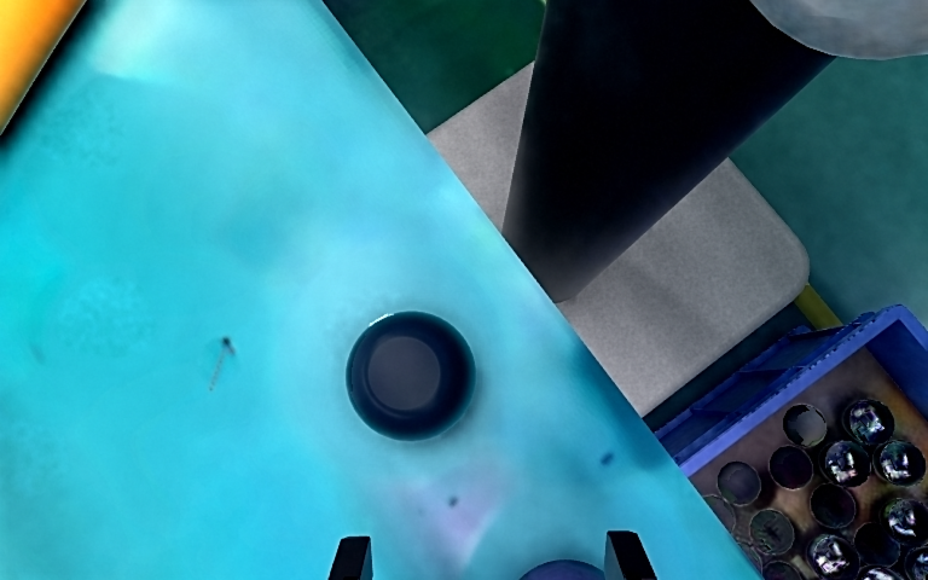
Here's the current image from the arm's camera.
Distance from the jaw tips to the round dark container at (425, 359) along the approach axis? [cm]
8.6

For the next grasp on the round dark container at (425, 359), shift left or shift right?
left

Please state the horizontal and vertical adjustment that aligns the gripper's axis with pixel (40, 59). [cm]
left: 22.4 / up: 14.8

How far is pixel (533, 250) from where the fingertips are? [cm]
38.5

